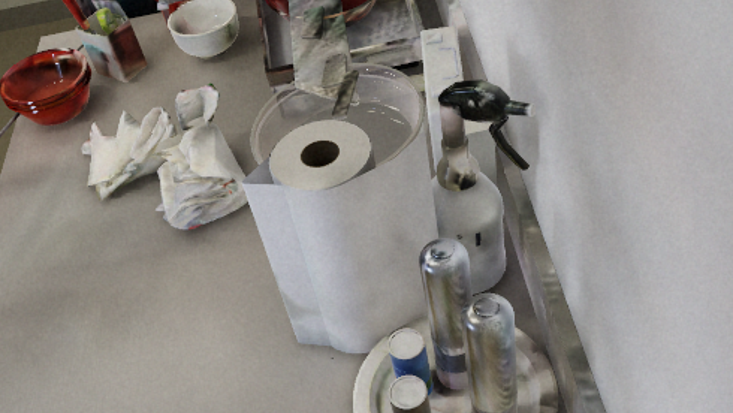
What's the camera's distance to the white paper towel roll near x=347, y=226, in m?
Around 0.86 m.

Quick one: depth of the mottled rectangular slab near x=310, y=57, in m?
Roughly 1.32 m.

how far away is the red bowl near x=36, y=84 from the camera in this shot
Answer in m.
The red bowl near x=36, y=84 sits about 1.50 m away.

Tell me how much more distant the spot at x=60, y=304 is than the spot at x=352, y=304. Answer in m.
The spot at x=60, y=304 is farther by 0.20 m.

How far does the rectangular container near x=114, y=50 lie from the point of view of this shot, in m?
About 1.47 m from the camera.

